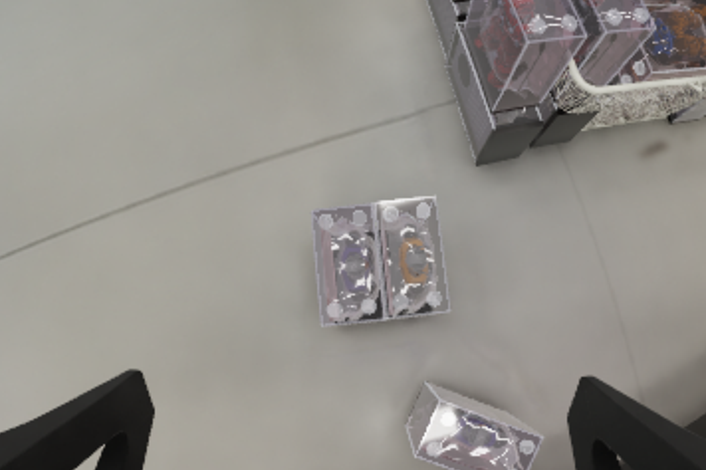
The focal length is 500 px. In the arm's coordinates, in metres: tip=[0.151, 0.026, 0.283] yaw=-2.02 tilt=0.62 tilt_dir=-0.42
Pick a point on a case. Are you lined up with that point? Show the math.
Case: pixel (472, 429)
Going straight down, the gripper lands at: (372, 342)
Gap right in the picture ≈ 0.073 m
Gap up in the picture ≈ -0.058 m
Picture right, in the arm's axes = (cos(yaw), sin(yaw)) = (cos(-2.02), sin(-2.02)) = (-0.434, -0.901)
Picture up, in the arm's axes = (-sin(yaw), cos(yaw)) = (0.901, -0.434)
Move = gap right * picture right + gap up * picture up = 0.073 * (-0.434, -0.901) + (-0.058) * (0.901, -0.434) = (-0.084, -0.041) m
Goal = tip + move = (0.151, 0.026) + (-0.084, -0.041) = (0.067, -0.015) m
Distance to move = sqrt((-0.084)^2 + (-0.041)^2) = 0.093 m
Lined up (within 0.02 m)? 0.093 >= 0.02, so no
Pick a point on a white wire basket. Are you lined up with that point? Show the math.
White wire basket: pixel (607, 104)
Going straight down, the gripper lands at: (372, 342)
Gap right in the picture ≈ 0.199 m
Gap up in the picture ≈ 0.197 m
Picture right, in the arm's axes = (cos(yaw), sin(yaw)) = (cos(-2.02), sin(-2.02)) = (-0.434, -0.901)
Picture up, in the arm's axes = (-sin(yaw), cos(yaw)) = (0.901, -0.434)
Move = gap right * picture right + gap up * picture up = 0.199 * (-0.434, -0.901) + 0.197 * (0.901, -0.434) = (0.091, -0.265) m
Goal = tip + move = (0.151, 0.026) + (0.091, -0.265) = (0.242, -0.239) m
Distance to move = sqrt(0.091^2 + (-0.265)^2) = 0.280 m
Lined up (within 0.02 m)? 0.280 >= 0.02, so no
